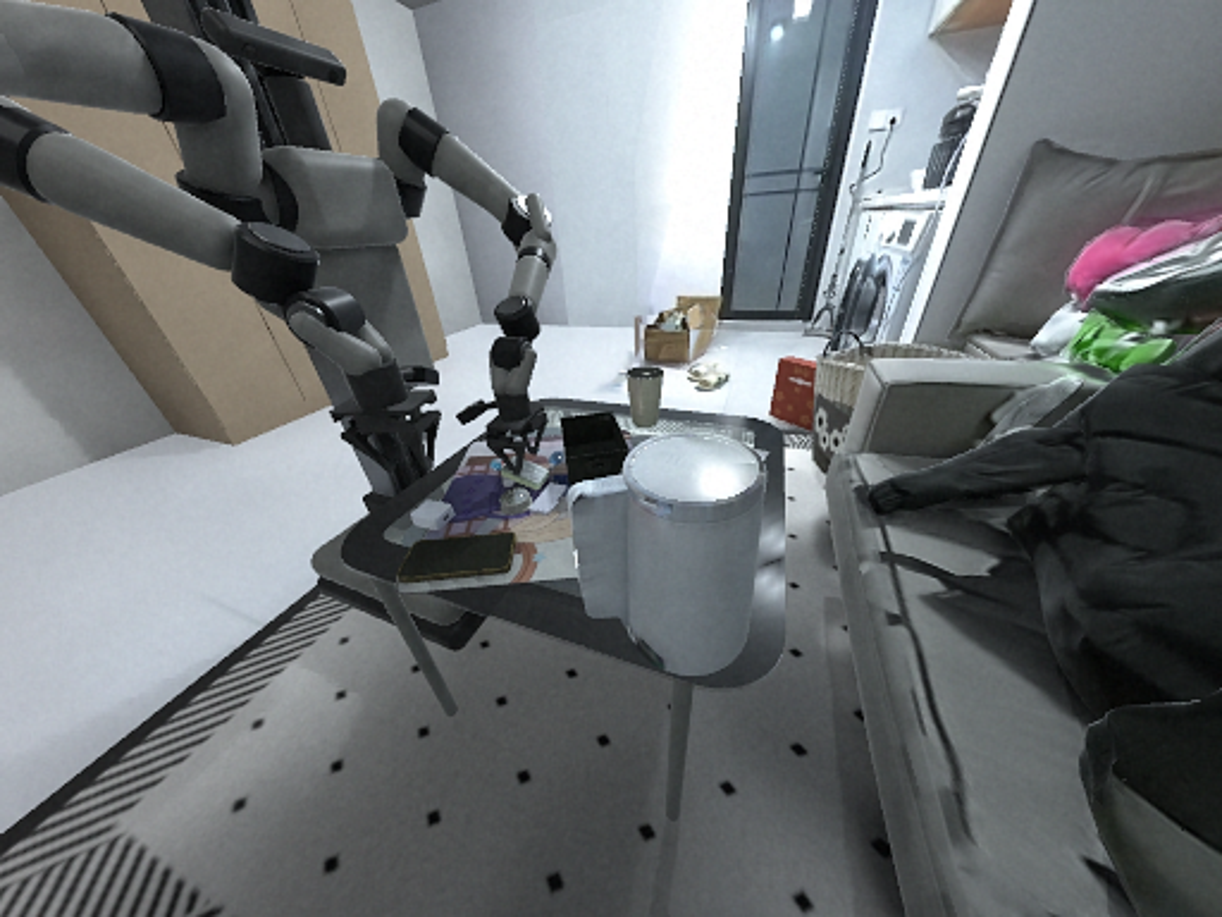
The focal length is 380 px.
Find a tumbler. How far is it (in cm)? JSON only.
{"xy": [645, 395], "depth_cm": 85.0}
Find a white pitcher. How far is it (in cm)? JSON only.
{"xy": [679, 579], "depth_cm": 34.2}
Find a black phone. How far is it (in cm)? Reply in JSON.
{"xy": [468, 564], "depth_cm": 54.5}
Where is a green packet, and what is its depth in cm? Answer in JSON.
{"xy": [1099, 342], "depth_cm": 81.1}
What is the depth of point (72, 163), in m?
0.305
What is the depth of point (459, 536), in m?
0.614
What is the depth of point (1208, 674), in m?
0.334
